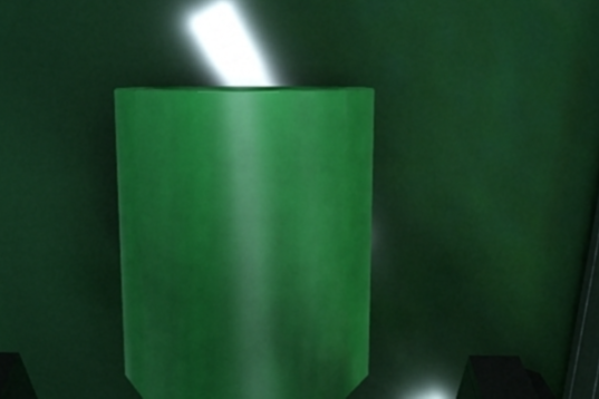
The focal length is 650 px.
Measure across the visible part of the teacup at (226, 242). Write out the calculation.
Actual size ≈ 4.4 cm
Endpoints: (120, 242), (371, 242)
Apparent size = 371 - 120 = 251 px
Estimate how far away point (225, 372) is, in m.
0.105
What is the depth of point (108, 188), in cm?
14.8
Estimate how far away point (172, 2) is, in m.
0.142
